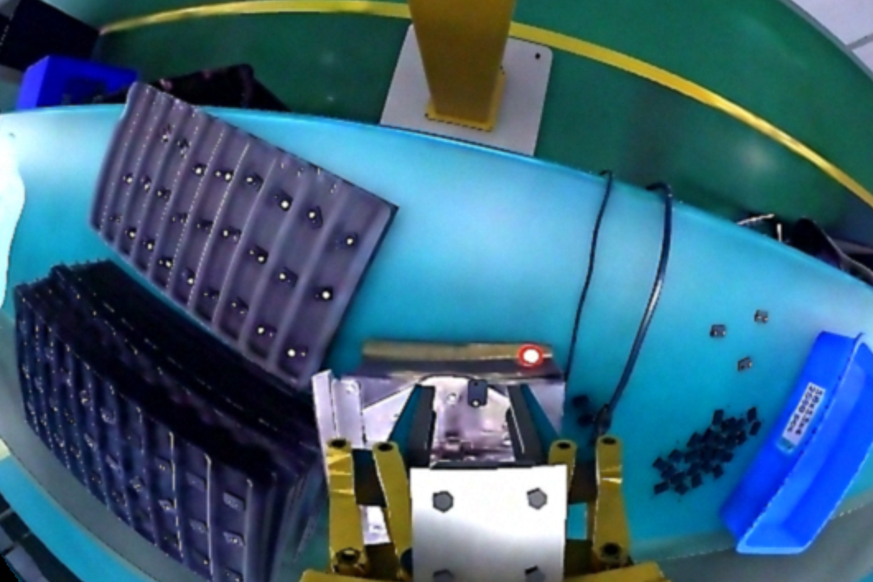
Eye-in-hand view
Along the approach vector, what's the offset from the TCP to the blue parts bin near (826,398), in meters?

0.059 m along the approach axis.

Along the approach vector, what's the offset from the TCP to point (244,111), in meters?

0.118 m along the approach axis.

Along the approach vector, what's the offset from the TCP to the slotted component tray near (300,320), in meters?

0.104 m along the approach axis.

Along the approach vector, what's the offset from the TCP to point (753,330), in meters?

0.116 m along the approach axis.

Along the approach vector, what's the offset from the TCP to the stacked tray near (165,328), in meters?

0.079 m along the approach axis.

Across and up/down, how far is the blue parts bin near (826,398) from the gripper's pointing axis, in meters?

The gripper should go 0.417 m right and 0.081 m down.

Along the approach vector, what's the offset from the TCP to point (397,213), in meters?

0.117 m along the approach axis.

